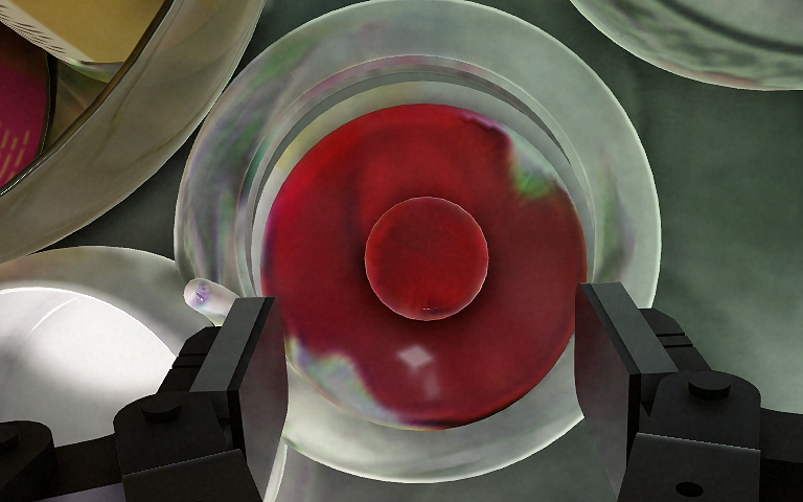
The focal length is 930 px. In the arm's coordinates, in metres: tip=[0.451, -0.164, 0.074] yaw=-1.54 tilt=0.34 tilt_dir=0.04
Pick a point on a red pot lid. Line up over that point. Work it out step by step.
Red pot lid: at (460, 278)
Going straight down, the gripper lands at: (428, 328)
Error right in the image: about 0.007 m
Error up in the image: about 0.012 m
Image right, in the arm's axes = (cos(yaw), sin(yaw)) = (cos(-1.54), sin(-1.54)) = (0.031, -1.000)
Image up, in the arm's axes = (-sin(yaw), cos(yaw)) = (1.000, 0.031)
Move = error right * image right + error up * image up = 0.007 * (0.031, -1.000) + 0.012 * (1.000, 0.031) = (0.012, -0.007) m
New position = tip + move = (0.451, -0.164) + (0.012, -0.007) = (0.463, -0.171) m
Length of the move = sqrt(0.012^2 + (-0.007)^2) = 0.014 m
Lined up before the move (within 0.02 m)? 0.014 < 0.02, so yes
